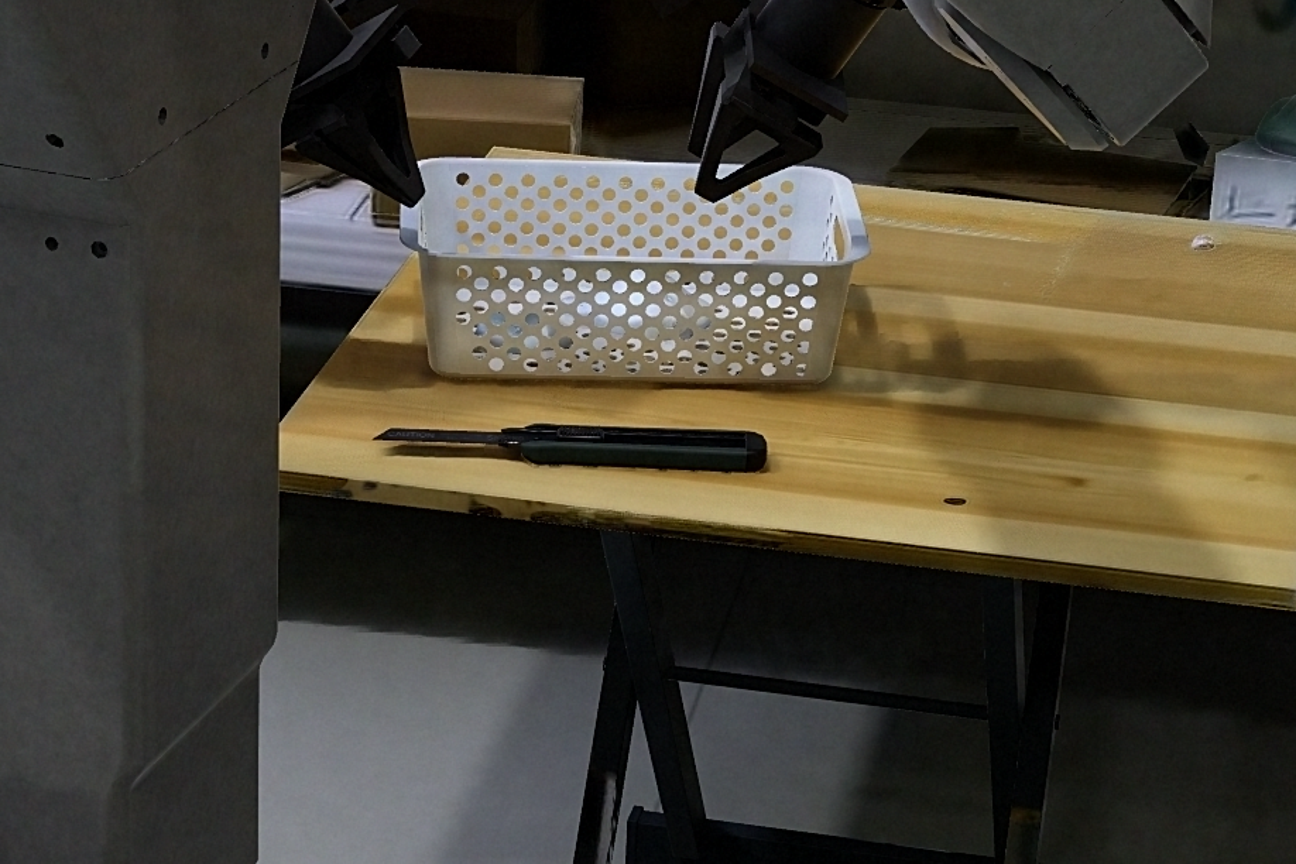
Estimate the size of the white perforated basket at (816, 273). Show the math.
Physical size ≈ 25.9 cm
Edges: (419, 267), (850, 275)
Size in pixels = √((850 - 419)² + (275 - 267)²) = 431 px
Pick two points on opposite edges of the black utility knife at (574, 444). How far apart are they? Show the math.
Physical size ≈ 22.8 cm
Edges: (372, 437), (767, 452)
Size in pixels = √((767 - 372)² + (452 - 437)²) = 395 px
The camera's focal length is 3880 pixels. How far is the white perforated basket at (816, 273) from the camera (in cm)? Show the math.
Depth = focal length × physical size / size in pixels = 3880 × 25.9 / 431 = 233.2 cm
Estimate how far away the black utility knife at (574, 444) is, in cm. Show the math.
Depth = focal length × physical size / size in pixels = 3880 × 22.8 / 395 = 224.0 cm
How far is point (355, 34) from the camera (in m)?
2.237
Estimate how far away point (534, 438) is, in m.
2.247
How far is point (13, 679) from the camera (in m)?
1.753
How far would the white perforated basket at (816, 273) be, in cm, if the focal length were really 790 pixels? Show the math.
Depth = focal length × physical size / size in pixels = 790 × 25.9 / 431 = 47.5 cm
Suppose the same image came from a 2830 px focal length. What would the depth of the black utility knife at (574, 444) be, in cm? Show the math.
Depth = focal length × physical size / size in pixels = 2830 × 22.8 / 395 = 163.4 cm
